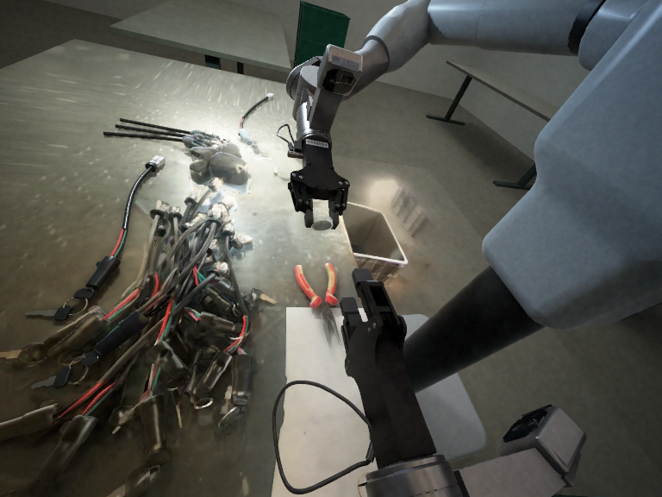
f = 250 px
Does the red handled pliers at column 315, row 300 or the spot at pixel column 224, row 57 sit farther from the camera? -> spot at pixel column 224, row 57
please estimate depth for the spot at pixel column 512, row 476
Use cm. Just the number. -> 16.1
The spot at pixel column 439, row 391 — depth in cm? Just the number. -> 86.3
